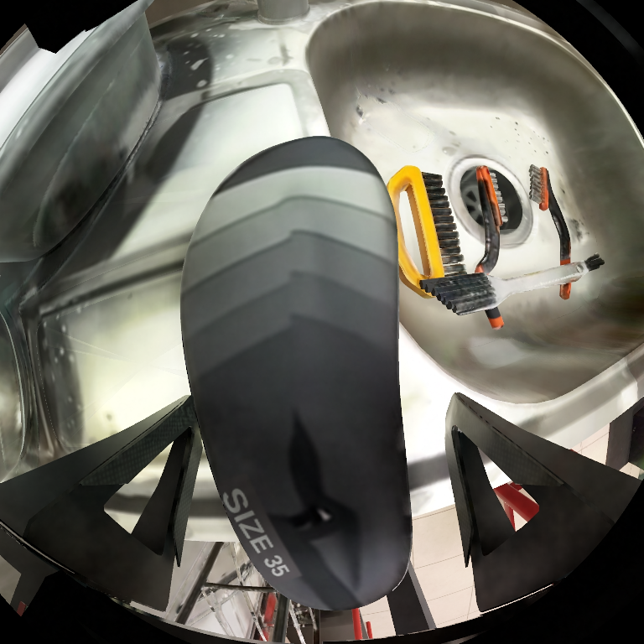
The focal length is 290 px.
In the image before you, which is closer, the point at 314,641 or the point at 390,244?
the point at 390,244

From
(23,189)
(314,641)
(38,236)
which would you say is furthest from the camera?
(314,641)

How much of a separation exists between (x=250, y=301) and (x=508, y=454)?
0.320ft

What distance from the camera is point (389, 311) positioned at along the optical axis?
0.101 meters

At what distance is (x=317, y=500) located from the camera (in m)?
0.096

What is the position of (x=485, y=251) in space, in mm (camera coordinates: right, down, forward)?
(152, -65, 236)

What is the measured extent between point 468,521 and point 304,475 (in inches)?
2.38

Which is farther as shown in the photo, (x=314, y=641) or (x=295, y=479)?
(x=314, y=641)

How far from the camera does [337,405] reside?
9.9 centimetres

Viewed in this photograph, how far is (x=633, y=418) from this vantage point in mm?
857

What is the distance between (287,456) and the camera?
3.84 inches

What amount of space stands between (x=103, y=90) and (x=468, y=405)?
192mm

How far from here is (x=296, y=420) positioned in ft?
0.326

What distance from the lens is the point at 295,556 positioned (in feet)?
0.303

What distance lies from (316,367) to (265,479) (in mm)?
47

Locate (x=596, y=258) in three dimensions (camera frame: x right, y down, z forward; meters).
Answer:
(0.309, -0.071, 0.217)

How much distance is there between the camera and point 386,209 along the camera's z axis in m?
0.108
